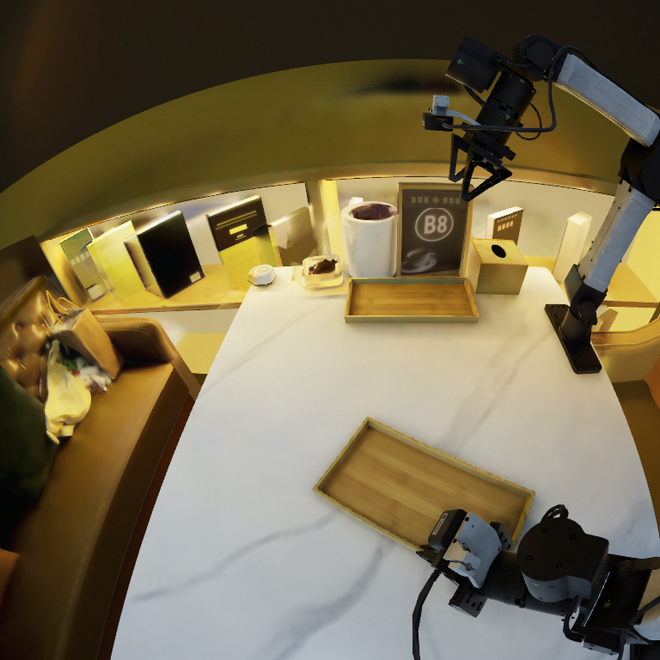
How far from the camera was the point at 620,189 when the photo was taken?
1.137 feet

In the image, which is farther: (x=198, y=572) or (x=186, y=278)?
(x=186, y=278)

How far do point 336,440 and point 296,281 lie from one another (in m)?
0.451

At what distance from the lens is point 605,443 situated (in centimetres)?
38.3

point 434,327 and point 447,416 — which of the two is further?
point 434,327

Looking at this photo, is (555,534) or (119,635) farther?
(119,635)

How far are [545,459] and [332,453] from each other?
331 millimetres

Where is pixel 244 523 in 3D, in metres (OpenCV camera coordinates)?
(-0.119, 0.271, 0.392)

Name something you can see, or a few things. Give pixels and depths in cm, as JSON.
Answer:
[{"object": "black book", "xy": [167, 267], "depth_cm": 101.7}, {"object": "light wooden tray", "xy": [430, 304], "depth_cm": 67.9}, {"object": "light wooden tissue box", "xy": [485, 262], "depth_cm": 64.0}, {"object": "cream book", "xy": [566, 253], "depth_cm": 80.6}]

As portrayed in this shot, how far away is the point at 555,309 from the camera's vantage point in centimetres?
61.2

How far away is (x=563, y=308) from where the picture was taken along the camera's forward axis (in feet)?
2.010

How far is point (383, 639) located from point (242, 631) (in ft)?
0.568

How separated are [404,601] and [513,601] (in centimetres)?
14.4

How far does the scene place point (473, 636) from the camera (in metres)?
0.240

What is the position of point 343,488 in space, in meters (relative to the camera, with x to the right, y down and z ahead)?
(0.018, 0.219, 0.416)

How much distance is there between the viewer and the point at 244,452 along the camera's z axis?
48.0 cm

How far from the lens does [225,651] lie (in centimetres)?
25.2

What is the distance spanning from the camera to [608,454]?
0.368 m
